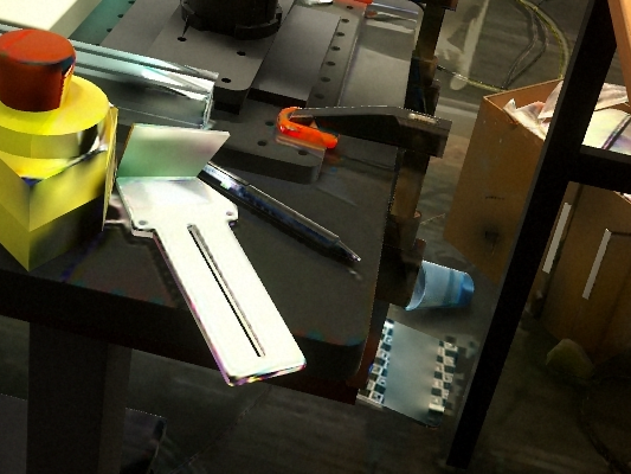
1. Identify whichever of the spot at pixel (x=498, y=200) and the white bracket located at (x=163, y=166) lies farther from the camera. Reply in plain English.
From the camera's viewpoint, the farther of the spot at pixel (x=498, y=200) and the white bracket located at (x=163, y=166) is the spot at pixel (x=498, y=200).
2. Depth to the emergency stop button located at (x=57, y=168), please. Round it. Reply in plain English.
From the lens, the emergency stop button located at (x=57, y=168) is about 0.52 meters away.
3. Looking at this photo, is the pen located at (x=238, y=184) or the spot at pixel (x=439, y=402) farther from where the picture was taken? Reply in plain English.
Of the pen located at (x=238, y=184) and the spot at pixel (x=439, y=402), the camera is farther from the spot at pixel (x=439, y=402).
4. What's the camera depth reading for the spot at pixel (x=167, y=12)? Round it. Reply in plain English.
The scene depth at the spot at pixel (x=167, y=12) is 0.75 meters.
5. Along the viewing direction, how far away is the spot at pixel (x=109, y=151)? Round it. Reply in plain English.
From where the picture was taken, the spot at pixel (x=109, y=151) is about 0.55 meters away.
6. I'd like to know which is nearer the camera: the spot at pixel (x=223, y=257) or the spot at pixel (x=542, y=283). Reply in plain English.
Between the spot at pixel (x=223, y=257) and the spot at pixel (x=542, y=283), the lens is nearest to the spot at pixel (x=223, y=257).
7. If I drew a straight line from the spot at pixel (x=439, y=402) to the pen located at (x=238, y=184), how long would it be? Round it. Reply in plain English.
Measured in 3D, the distance from the spot at pixel (x=439, y=402) to the pen located at (x=238, y=184) is 1.11 meters.
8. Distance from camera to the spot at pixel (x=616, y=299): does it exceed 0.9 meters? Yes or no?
yes
